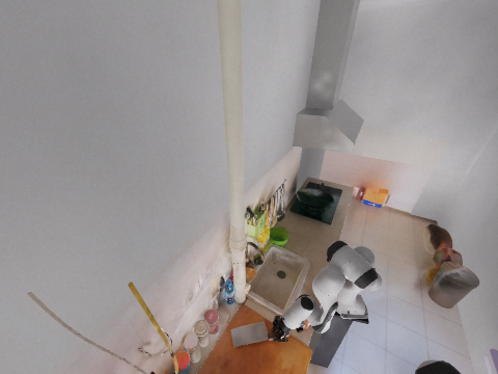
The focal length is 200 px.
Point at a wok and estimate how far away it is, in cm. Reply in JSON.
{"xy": [311, 194], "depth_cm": 227.1}
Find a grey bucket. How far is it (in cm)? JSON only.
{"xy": [463, 283], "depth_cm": 185.4}
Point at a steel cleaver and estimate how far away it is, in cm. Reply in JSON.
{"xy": [247, 337], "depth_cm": 118.9}
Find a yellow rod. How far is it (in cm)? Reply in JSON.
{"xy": [154, 320], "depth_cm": 65.9}
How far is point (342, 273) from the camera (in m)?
0.890
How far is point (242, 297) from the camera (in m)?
1.340
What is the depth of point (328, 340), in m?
1.475
